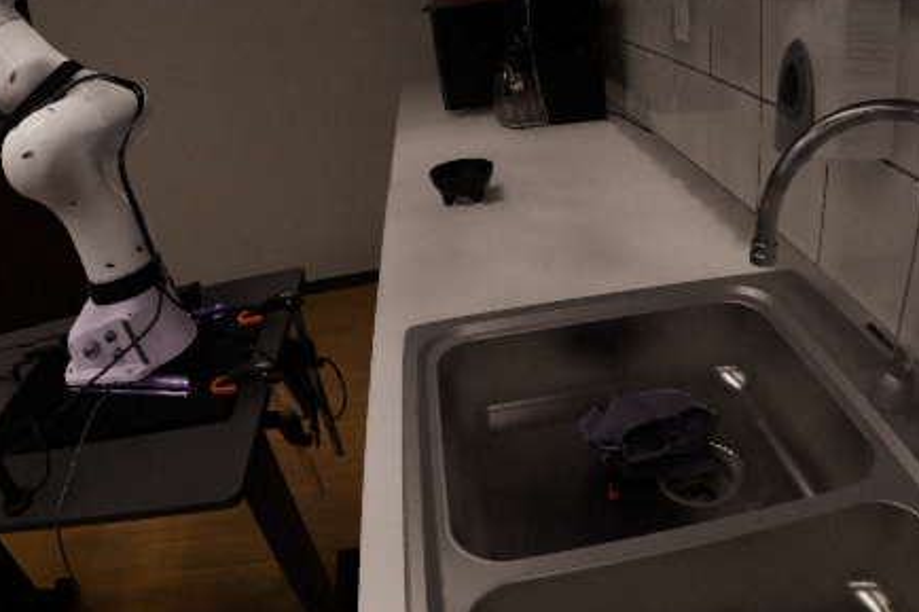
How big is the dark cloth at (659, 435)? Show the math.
True size ~ 14.7 cm
Edges: (582, 432), (710, 437)
Size in pixels = sqrt((710 - 582)**2 + (437 - 432)**2) = 128 px
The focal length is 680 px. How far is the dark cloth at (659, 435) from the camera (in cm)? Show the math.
Distance = focal length * true size / size in pixels = 680 * 14.7 / 128 = 78.1 cm
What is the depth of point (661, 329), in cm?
87.1
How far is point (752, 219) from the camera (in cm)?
106.6
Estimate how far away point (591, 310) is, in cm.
86.3
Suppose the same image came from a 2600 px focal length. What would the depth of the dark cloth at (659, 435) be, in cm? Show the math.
Distance = focal length * true size / size in pixels = 2600 * 14.7 / 128 = 298.6 cm
